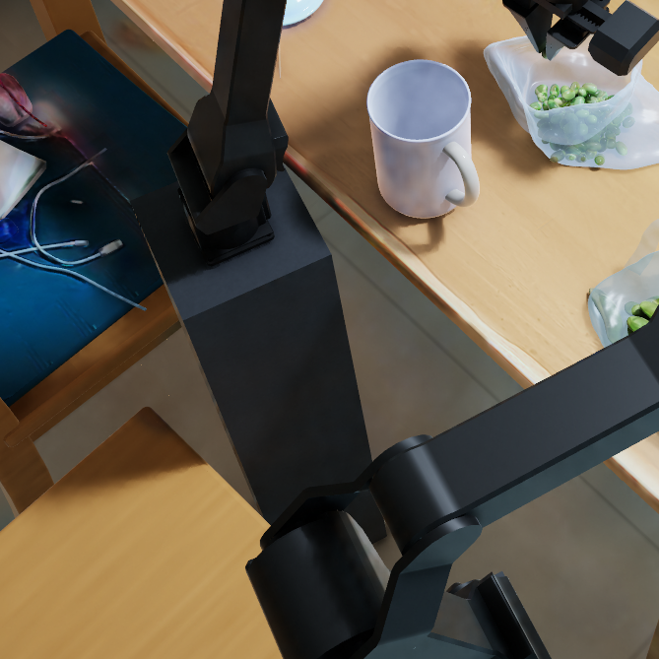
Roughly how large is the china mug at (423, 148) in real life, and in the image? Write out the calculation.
True size ≈ 14.5 cm
Opposite edges: (414, 60), (430, 217)
Size in pixels = √((430 − 414)² + (217 − 60)²) = 158 px
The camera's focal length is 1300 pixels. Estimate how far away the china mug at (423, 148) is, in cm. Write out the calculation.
Depth = focal length × true size / size in pixels = 1300 × 14.5 / 158 = 119.3 cm
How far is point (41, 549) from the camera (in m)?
1.300
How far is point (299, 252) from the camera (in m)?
1.159
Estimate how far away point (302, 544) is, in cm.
61.9
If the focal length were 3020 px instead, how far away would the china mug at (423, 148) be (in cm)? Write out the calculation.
Depth = focal length × true size / size in pixels = 3020 × 14.5 / 158 = 277.2 cm
